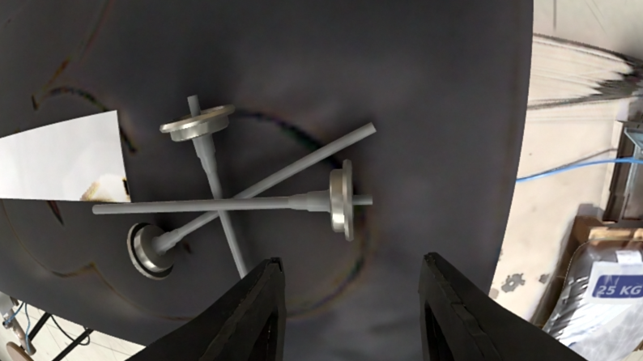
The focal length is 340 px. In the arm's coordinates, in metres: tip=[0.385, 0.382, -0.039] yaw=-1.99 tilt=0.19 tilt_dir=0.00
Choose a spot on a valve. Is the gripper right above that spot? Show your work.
Valve: pixel (340, 218)
Going straight down, the gripper lands at: (362, 197)
Error right in the picture ≈ -0.007 m
Error up in the picture ≈ 0.003 m
Picture right, in the arm's axes = (cos(yaw), sin(yaw)) = (cos(-1.99), sin(-1.99)) = (-0.407, -0.913)
Picture up, in the arm's axes = (-sin(yaw), cos(yaw)) = (0.913, -0.407)
Move = error right × picture right + error up × picture up = -0.007 × (-0.407, -0.913) + 0.003 × (0.913, -0.407) = (0.006, 0.005) m
Goal = tip + move = (0.385, 0.382) + (0.006, 0.005) = (0.391, 0.387) m
Distance to move = √(0.006² + 0.005²) = 0.008 m
Lined up (within 0.02 m)? 0.008 < 0.02, so yes
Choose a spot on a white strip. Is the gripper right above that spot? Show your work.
White strip: pixel (44, 164)
Going straight down, the gripper lands at: (362, 197)
Error right in the picture ≈ -0.206 m
Error up in the picture ≈ 0.024 m
Picture right, in the arm's axes = (cos(yaw), sin(yaw)) = (cos(-1.99), sin(-1.99)) = (-0.407, -0.913)
Picture up, in the arm's axes = (-sin(yaw), cos(yaw)) = (0.913, -0.407)
Move = error right × picture right + error up × picture up = -0.206 × (-0.407, -0.913) + 0.024 × (0.913, -0.407) = (0.106, 0.178) m
Goal = tip + move = (0.385, 0.382) + (0.106, 0.178) = (0.491, 0.560) m
Distance to move = √(0.106² + 0.178²) = 0.207 m
Lined up (within 0.02 m)? 0.207 ≥ 0.02, so no
